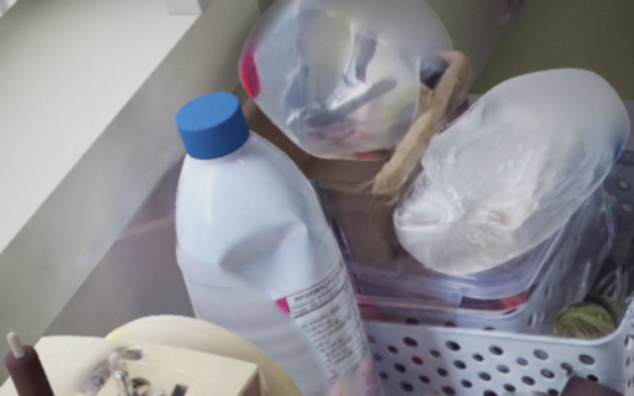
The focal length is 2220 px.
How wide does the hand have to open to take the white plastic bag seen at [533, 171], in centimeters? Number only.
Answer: 8.5
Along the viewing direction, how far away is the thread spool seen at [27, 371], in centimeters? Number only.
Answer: 86.2
